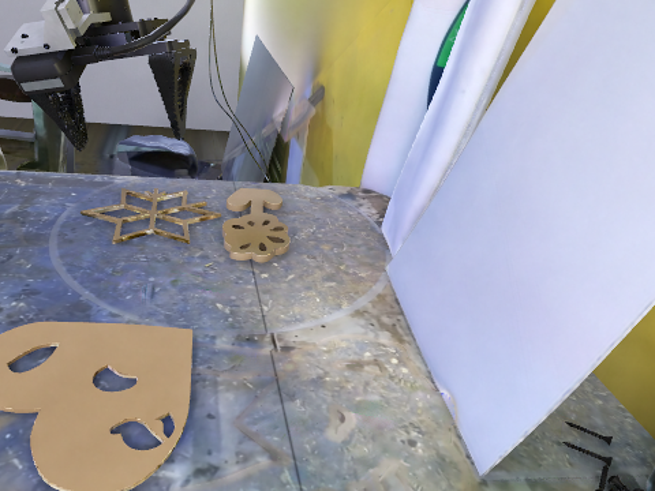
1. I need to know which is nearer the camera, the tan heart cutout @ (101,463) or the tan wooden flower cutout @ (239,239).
the tan heart cutout
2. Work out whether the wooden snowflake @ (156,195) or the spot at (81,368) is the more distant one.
the wooden snowflake @ (156,195)
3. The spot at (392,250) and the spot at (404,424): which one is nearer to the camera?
the spot at (404,424)
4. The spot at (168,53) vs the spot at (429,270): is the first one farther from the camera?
nope
